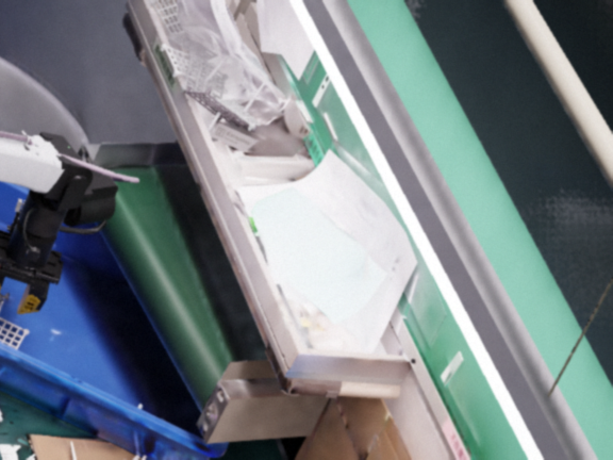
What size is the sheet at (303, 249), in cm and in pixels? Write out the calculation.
Actual size ~ 19.7 cm
Edges: (254, 204), (363, 305)
Apparent size = sqrt((363 - 254)**2 + (305 - 204)**2) = 149 px
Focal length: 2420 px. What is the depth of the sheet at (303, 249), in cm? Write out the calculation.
Depth = focal length * actual size / apparent size = 2420 * 19.7 / 149 = 320.0 cm
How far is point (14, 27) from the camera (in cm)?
446.9
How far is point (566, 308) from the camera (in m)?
2.74
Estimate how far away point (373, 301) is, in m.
3.10
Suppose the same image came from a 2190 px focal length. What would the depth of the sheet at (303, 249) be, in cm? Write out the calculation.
Depth = focal length * actual size / apparent size = 2190 * 19.7 / 149 = 289.6 cm
